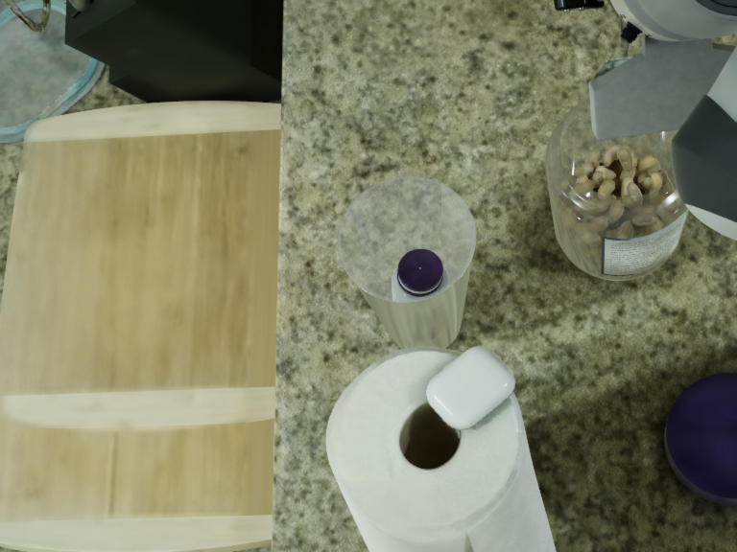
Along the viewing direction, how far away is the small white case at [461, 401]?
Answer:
1.08 m
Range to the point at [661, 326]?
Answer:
1.40 m
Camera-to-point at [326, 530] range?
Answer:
1.36 m
